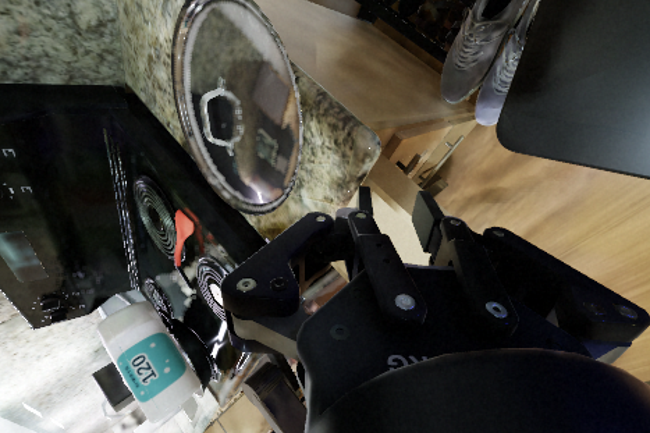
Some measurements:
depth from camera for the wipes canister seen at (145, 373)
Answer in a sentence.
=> The depth is 0.630 meters.
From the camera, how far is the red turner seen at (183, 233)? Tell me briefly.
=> 0.523 meters, roughly.
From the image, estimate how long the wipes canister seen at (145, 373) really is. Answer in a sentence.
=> My estimate is 0.272 meters.
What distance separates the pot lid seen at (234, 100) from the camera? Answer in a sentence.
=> It's roughly 0.380 meters from the lens.
